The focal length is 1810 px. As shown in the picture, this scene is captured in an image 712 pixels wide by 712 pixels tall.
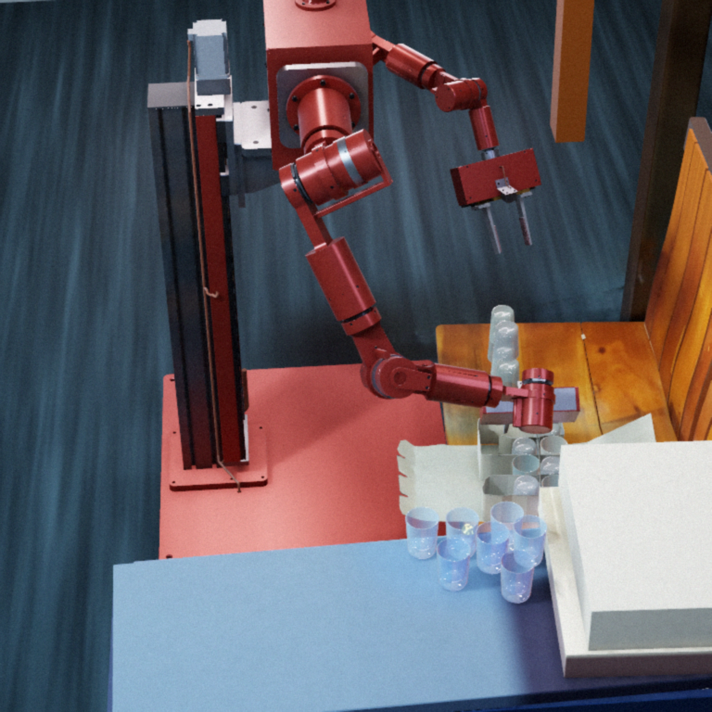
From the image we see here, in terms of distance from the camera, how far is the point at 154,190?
4835 millimetres

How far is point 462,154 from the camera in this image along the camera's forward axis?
4953 millimetres

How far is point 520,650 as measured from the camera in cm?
253.4

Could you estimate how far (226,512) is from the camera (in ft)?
11.30

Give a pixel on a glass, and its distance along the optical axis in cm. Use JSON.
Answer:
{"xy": [453, 555], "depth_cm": 263.6}

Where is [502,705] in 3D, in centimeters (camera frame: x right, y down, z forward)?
(20.0, 47.9, 248.1)

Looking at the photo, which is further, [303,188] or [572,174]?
[572,174]

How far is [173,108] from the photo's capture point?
3026 millimetres

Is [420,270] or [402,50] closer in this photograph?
[402,50]

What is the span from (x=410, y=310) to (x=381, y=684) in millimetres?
1989

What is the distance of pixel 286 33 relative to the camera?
2884mm

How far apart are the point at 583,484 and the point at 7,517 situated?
162.7cm

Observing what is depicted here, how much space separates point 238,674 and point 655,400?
48.29 inches

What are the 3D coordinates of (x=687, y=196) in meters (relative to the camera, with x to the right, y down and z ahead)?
(0.609, -0.294, 3.330)

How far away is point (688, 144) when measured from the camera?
332.4 cm

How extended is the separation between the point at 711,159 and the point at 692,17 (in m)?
0.42

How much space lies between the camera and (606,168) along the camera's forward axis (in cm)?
488.4

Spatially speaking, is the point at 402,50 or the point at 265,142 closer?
the point at 265,142
